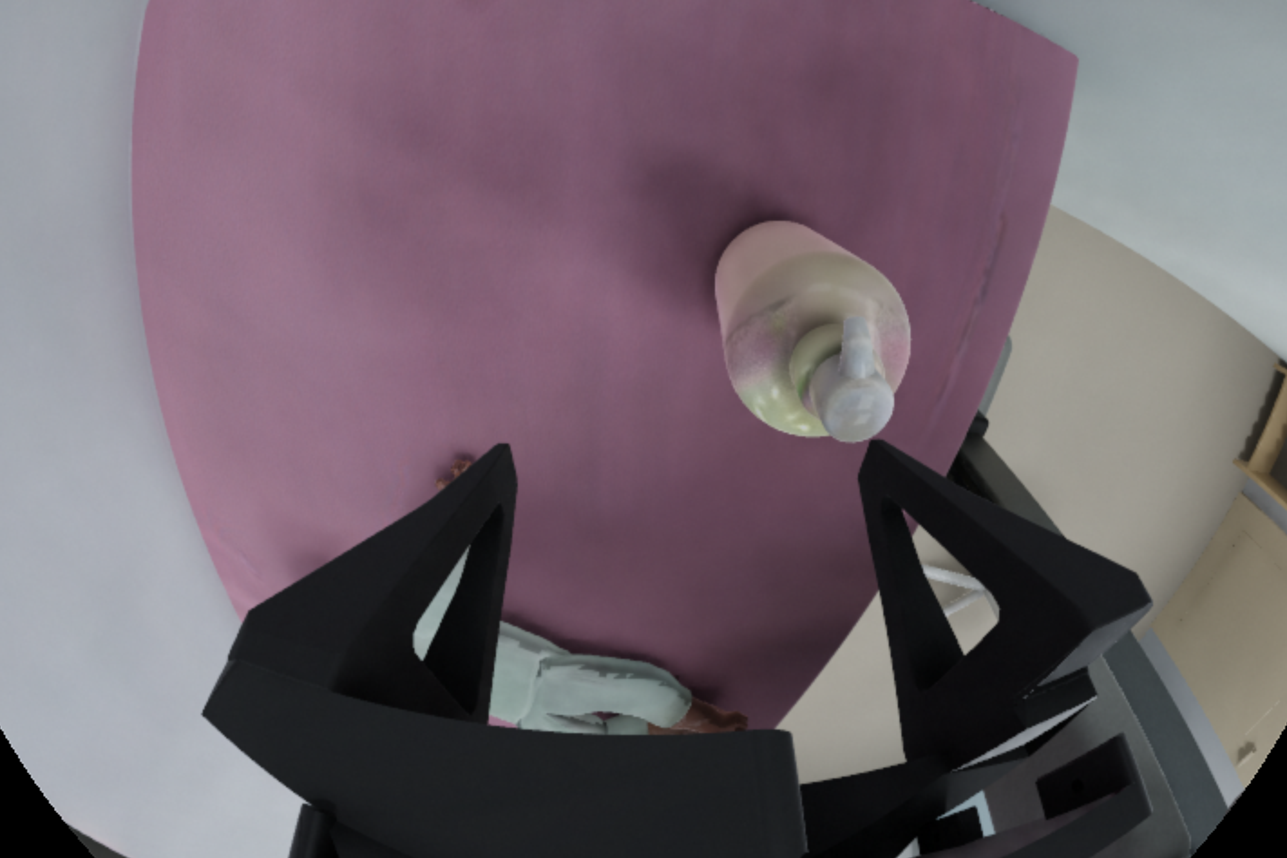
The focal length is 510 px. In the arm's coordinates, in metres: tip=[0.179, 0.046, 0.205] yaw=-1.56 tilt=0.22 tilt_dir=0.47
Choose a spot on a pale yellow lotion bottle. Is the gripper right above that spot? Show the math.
Pale yellow lotion bottle: pixel (788, 359)
Spot straight below the gripper: (695, 276)
Error right in the image: about 0.035 m
Error up in the image: about 0.000 m
Image right, in the arm's axes = (cos(yaw), sin(yaw)) = (cos(-1.56), sin(-1.56)) = (0.011, -1.000)
Image up, in the arm's axes = (-sin(yaw), cos(yaw)) = (1.000, 0.011)
Move = error right * image right + error up * image up = 0.035 * (0.011, -1.000) + 0.000 * (1.000, 0.011) = (0.000, -0.035) m
New position = tip + move = (0.179, 0.046) + (0.000, -0.035) = (0.179, 0.011) m
Length of the move = sqrt(0.000^2 + (-0.035)^2) = 0.035 m
Lined up (within 0.02 m)? 0.035 >= 0.02, so no
